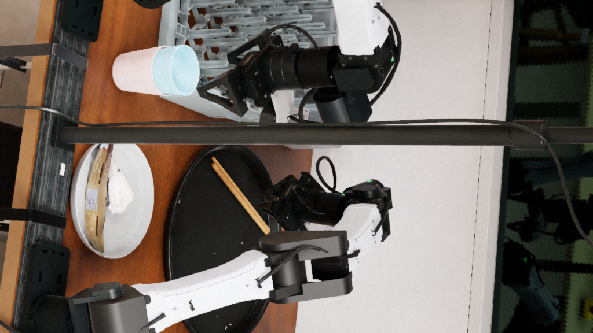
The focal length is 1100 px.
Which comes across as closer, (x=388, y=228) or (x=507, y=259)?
(x=388, y=228)

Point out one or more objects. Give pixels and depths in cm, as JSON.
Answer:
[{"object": "crumpled white tissue", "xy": [123, 192], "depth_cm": 165.3}, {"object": "pink cup", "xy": [133, 74], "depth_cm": 164.0}, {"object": "blue cup", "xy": [167, 63], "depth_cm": 160.6}, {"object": "thin black cable", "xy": [562, 180], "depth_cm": 115.8}]

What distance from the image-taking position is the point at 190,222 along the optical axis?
6.069 ft

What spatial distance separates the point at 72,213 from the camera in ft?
5.180

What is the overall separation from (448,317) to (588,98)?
48.3 centimetres

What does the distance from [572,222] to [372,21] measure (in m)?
0.780

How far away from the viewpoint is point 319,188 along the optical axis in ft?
6.316

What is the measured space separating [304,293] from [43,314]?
365 millimetres

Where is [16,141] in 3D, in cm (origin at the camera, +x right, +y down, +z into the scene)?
(-49.7, -4.4, 194.5)

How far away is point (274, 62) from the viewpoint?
1531 millimetres

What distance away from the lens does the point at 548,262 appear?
2.018 meters

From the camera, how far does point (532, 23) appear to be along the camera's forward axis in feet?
6.949

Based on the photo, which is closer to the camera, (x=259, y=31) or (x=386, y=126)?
(x=386, y=126)

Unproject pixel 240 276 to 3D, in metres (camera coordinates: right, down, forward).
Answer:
(-0.078, 0.153, 1.525)

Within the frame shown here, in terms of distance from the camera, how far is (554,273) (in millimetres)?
2008

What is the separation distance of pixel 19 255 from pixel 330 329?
31.82 inches

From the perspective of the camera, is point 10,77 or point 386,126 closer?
point 386,126

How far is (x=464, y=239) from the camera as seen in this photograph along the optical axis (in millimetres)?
2049
